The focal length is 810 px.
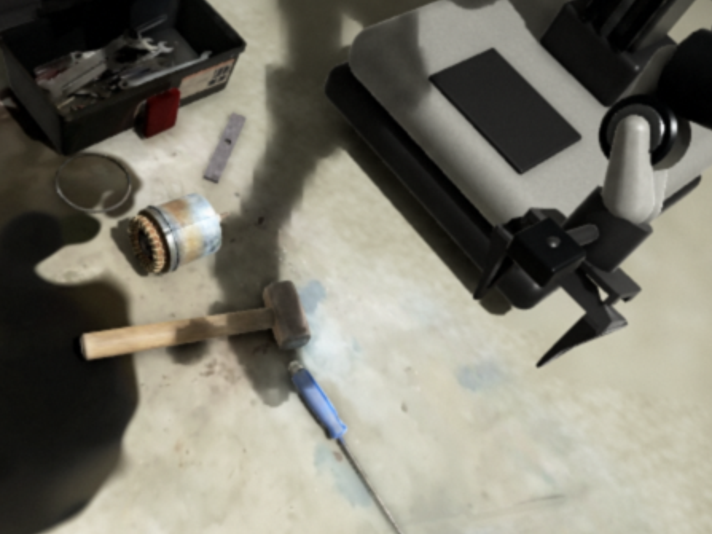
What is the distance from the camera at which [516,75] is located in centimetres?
125.3

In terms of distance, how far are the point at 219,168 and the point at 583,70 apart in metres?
0.584

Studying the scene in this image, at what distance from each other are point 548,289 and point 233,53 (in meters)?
0.586

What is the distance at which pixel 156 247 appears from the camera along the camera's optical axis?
103.1 cm

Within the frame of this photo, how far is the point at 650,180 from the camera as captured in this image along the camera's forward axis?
63.9 centimetres

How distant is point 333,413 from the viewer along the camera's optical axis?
104.8 centimetres

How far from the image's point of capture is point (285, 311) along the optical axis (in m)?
1.086

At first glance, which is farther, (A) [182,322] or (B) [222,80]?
(B) [222,80]

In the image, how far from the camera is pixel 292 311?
1.089m

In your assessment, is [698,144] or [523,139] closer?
[523,139]

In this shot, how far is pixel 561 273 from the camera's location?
1.991ft

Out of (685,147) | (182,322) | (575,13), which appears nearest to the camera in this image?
(685,147)

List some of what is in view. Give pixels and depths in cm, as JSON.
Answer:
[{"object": "hammer", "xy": [147, 337], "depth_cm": 101.0}, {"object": "rusty metal cylinder", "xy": [155, 236], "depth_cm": 103.0}, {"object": "grey metal bar", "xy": [223, 153], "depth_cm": 123.9}, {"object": "blue screwdriver", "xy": [297, 370], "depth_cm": 106.8}, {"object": "largest spanner", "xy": [93, 59], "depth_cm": 120.6}]

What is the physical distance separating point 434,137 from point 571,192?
0.207 m

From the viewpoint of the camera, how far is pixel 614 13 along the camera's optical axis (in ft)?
3.977

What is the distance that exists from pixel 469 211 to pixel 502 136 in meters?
0.117

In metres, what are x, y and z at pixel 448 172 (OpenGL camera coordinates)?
(0.134, 0.137, -1.194)

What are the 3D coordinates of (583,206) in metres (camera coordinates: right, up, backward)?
(0.184, 0.049, -0.671)
